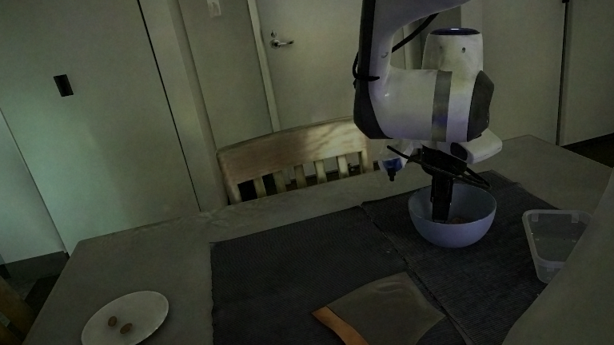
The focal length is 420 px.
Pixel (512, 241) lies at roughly 74.2 cm from the camera.
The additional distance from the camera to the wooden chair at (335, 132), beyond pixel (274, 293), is 42.7 cm.
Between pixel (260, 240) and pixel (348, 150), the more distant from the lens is pixel (348, 150).
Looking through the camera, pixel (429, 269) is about 70.8 cm away.
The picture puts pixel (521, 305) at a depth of 60.6 cm.
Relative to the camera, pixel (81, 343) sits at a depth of 67.9 cm.
